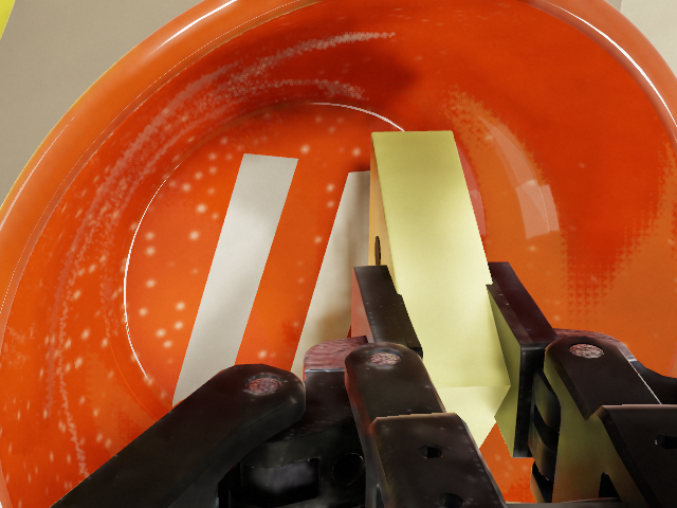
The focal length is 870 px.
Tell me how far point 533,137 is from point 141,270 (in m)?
0.095

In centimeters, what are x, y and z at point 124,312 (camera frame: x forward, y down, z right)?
(19.8, 1.3, -4.9)

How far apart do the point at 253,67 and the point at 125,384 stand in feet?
0.257

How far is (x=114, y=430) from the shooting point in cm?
19.6

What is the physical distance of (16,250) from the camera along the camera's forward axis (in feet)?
0.428

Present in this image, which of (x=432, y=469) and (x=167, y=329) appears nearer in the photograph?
(x=432, y=469)

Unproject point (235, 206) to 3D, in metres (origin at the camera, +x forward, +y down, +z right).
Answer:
(0.200, -0.011, -0.024)

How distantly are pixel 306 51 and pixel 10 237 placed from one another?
7.7 cm

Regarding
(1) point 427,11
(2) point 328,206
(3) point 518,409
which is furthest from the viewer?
(2) point 328,206

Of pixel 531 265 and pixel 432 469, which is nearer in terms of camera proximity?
pixel 432 469

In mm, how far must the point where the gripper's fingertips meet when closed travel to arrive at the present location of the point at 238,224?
52

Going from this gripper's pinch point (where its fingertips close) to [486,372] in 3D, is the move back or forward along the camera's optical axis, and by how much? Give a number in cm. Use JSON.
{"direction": "back", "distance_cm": 2.9}

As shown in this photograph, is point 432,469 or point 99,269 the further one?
point 99,269

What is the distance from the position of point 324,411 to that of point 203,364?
0.297ft

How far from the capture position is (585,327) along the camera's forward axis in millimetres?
219

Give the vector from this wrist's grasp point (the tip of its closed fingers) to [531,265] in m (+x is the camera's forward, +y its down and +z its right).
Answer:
(0.047, -0.009, 0.031)

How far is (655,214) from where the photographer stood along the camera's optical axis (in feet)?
0.635

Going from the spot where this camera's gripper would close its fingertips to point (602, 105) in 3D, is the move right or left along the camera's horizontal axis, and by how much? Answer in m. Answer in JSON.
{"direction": "right", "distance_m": 0.036}

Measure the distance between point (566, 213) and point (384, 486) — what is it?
130 mm

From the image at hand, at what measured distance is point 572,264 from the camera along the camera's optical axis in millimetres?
218

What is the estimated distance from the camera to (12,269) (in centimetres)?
13.1

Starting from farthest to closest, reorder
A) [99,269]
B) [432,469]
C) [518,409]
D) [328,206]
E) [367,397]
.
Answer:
[328,206], [99,269], [518,409], [367,397], [432,469]

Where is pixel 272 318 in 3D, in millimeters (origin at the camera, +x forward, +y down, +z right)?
(215, 16, -16)

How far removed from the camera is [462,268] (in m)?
0.163

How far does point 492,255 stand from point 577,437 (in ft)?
0.367

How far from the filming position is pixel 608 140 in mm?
189

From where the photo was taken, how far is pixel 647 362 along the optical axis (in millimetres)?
207
